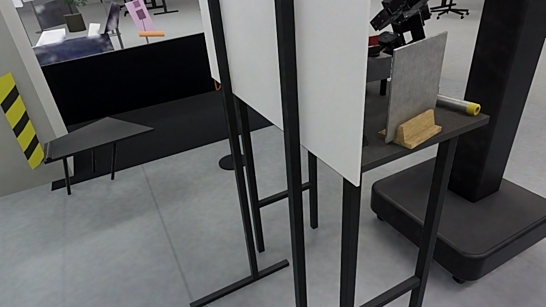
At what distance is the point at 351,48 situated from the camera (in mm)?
516

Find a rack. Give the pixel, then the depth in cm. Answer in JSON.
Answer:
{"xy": [411, 134], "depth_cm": 71.2}

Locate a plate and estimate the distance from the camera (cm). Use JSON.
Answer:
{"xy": [414, 101], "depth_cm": 71.1}

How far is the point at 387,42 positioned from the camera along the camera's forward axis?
3.477 ft

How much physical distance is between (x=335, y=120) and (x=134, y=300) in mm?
1285

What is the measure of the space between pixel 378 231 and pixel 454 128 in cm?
103.9

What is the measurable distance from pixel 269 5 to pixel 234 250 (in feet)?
4.054

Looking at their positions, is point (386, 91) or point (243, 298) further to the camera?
point (243, 298)

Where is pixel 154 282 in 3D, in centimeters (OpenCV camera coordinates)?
(-52.3, 56.8, 153.4)

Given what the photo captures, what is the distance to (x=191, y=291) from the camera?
58.15 inches

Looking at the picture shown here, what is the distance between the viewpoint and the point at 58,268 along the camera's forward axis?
1.647 m

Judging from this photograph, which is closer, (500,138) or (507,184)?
(500,138)

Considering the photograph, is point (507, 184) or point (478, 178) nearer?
point (478, 178)

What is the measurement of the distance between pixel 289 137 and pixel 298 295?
51.1 centimetres

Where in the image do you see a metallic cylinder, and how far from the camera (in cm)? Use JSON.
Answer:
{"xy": [458, 104], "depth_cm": 81.8}

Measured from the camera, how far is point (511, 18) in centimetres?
115.1

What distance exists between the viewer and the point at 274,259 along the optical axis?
159.1 cm

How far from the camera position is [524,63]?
1.233 m

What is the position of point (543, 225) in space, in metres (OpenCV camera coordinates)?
(1.086, 0.290, 1.396)

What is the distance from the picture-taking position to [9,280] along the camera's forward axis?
1610mm
